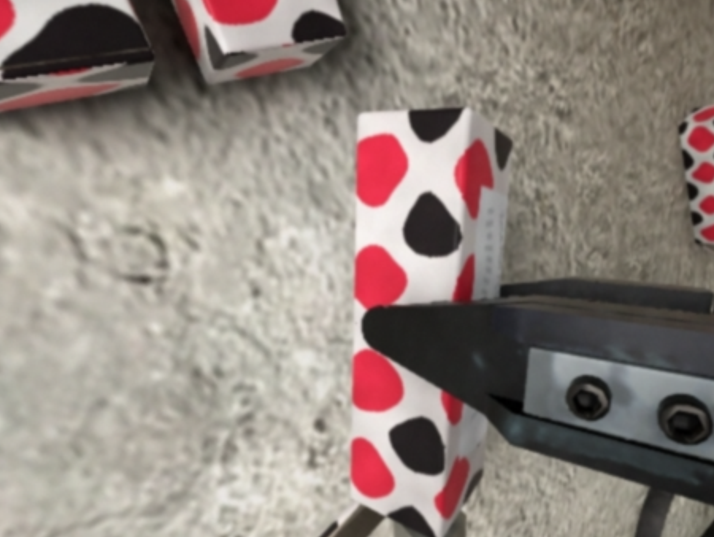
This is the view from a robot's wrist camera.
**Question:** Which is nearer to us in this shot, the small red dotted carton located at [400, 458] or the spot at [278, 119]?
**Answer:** small red dotted carton located at [400, 458]

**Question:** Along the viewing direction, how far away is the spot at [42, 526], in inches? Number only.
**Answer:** 4.0

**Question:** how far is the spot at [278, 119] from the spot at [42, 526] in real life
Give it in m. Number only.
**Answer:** 0.116

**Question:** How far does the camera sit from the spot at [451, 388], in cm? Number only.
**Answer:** 6.5

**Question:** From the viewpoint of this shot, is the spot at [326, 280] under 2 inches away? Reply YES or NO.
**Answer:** NO.

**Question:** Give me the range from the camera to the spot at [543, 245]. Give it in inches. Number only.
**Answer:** 7.0

